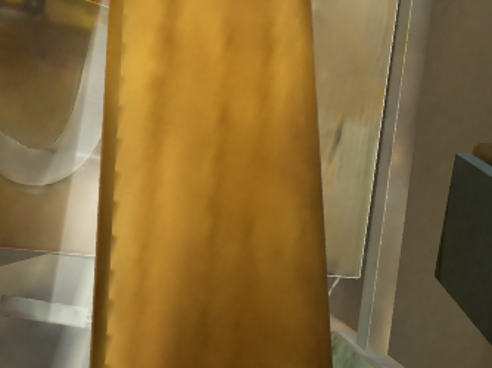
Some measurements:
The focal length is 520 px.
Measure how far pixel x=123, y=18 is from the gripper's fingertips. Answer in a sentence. I'd put it at 3cm.
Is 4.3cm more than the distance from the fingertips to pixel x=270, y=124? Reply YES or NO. YES.
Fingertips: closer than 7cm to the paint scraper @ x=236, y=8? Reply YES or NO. YES.
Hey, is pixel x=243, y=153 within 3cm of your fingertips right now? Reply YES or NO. YES.
